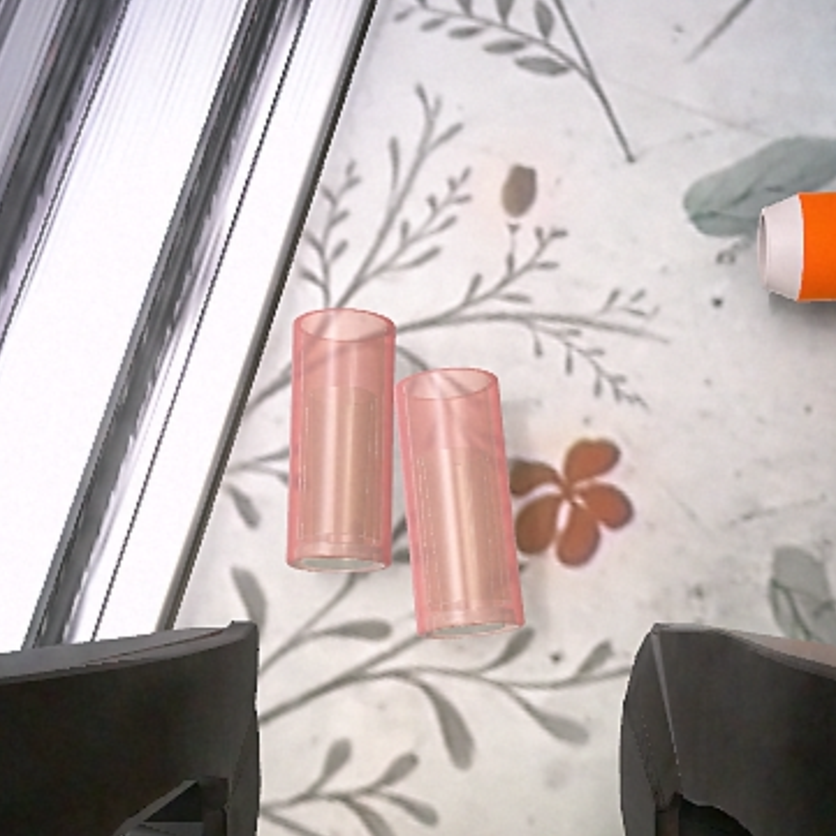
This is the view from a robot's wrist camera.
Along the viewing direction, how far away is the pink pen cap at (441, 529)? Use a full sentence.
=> The distance between the lens and the pink pen cap at (441, 529) is 6.8 inches.
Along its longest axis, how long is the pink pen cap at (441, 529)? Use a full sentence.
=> A ruler laid along the pink pen cap at (441, 529) would read about 1.4 inches.
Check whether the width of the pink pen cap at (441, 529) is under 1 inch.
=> Yes
